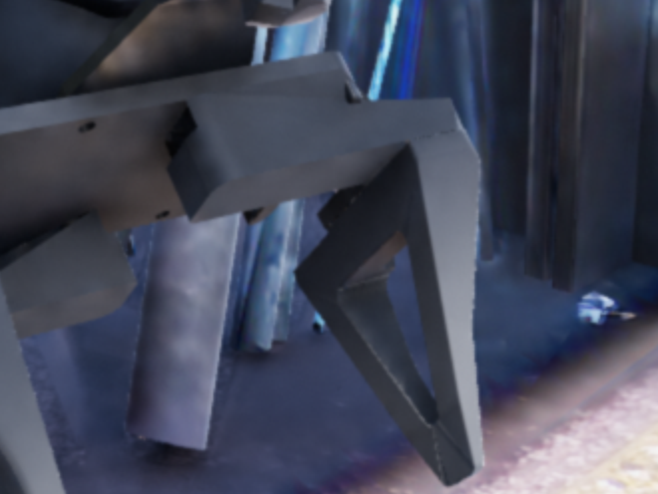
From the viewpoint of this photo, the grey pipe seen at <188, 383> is 713 mm away.
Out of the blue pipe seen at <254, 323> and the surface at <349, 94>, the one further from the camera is the blue pipe seen at <254, 323>.
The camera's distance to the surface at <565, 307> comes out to 932 mm.
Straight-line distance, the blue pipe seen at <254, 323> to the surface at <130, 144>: 565 mm.
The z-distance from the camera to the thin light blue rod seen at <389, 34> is 938 mm.
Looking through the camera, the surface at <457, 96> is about 1076 mm away.
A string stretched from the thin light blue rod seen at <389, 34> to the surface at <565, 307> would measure 228 mm.
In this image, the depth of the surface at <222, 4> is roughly 269 mm.
